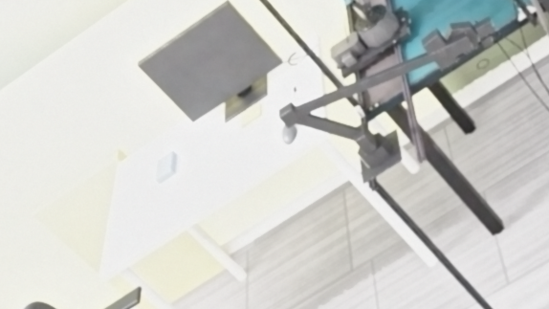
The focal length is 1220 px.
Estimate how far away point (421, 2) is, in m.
4.151
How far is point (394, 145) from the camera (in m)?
3.560
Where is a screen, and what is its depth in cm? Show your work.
Pixel: (232, 70)
Edge pixels: (170, 100), (262, 36)
Size in pixels = sqrt((262 - 170)**2 + (100 - 36)**2) = 112 px
Real size ~ 42.7 cm
Depth = focal length * real size / size in pixels = 1220 * 42.7 / 112 = 465.1 cm
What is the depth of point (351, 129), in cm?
350.9
